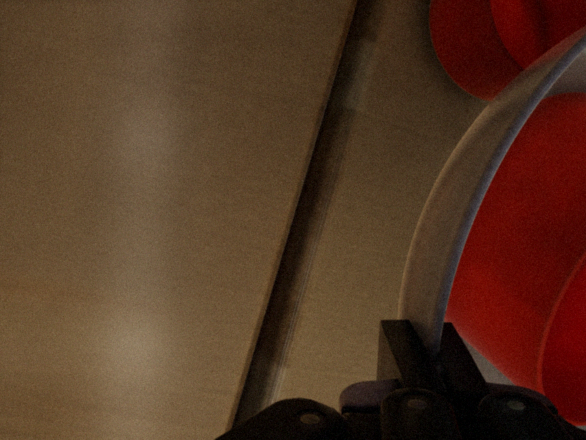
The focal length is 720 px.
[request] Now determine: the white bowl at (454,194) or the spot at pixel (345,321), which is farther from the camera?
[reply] the spot at pixel (345,321)
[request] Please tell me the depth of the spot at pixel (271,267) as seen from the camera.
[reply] 27.6 cm
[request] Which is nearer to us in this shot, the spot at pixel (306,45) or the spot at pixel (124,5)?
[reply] the spot at pixel (124,5)
